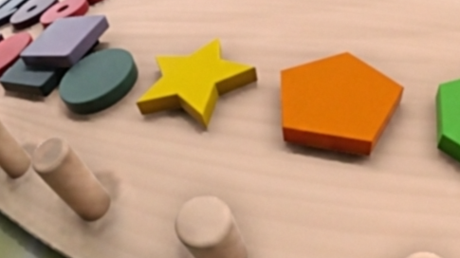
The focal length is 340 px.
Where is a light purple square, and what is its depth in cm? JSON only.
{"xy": [46, 49], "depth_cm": 12.1}
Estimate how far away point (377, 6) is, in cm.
13.2
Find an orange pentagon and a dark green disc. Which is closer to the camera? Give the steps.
Orange pentagon: pixel (313, 109), depth ≈ 8.6 cm
Dark green disc: pixel (114, 81), depth ≈ 10.7 cm
Compare the depths: 8.6 < 10.7
Closer: orange pentagon
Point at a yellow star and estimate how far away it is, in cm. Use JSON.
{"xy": [211, 76], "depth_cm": 10.2}
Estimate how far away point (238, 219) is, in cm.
7.3
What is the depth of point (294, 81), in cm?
9.5
